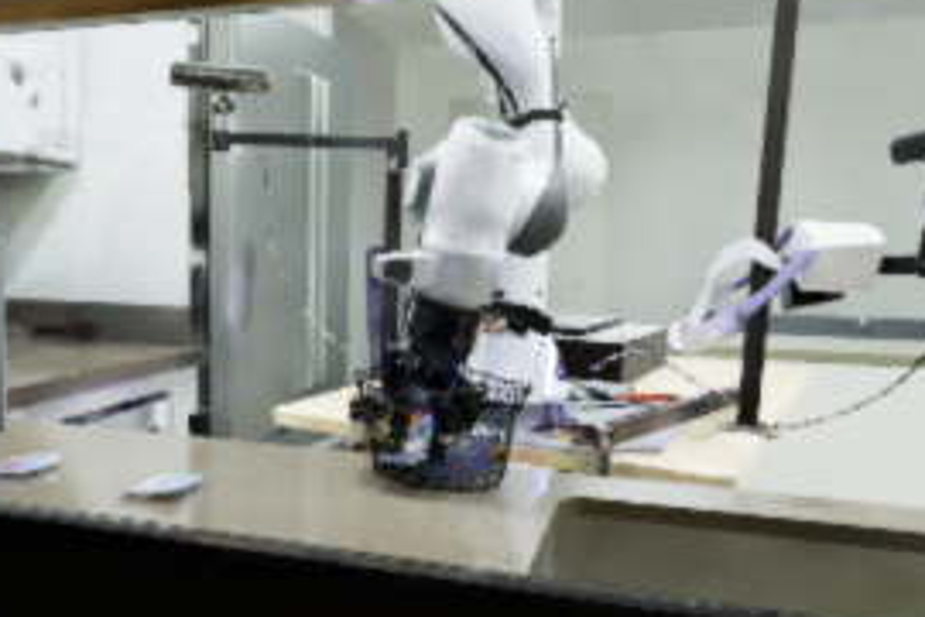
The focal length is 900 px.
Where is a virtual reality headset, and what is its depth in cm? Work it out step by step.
Location: (820, 269)
Edges: (692, 305), (883, 238)
Span in pixels = √((883 − 692)² + (305 − 238)²) = 202 px
Real span ≈ 29.5 cm
Depth = focal length × real span ÷ span in pixels = 900 × 29.5 ÷ 202 = 131.4 cm
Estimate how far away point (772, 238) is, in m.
1.332
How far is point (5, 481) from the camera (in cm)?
92.8
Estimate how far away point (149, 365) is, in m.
1.931
